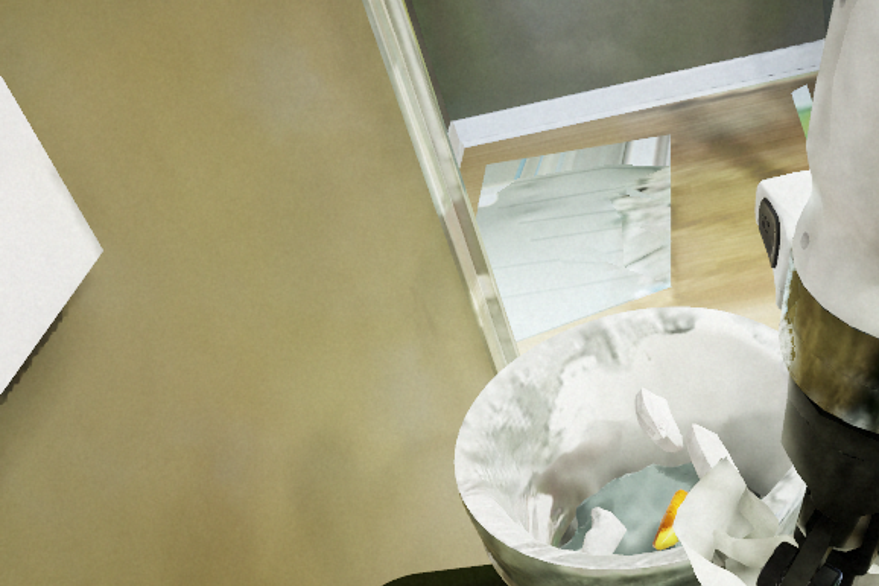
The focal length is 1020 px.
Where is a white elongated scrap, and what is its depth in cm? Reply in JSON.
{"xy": [663, 436], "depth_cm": 74.9}
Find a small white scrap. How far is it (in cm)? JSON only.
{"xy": [602, 522], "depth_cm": 73.1}
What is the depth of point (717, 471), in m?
0.55
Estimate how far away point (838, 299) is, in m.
0.33
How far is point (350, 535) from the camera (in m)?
1.07
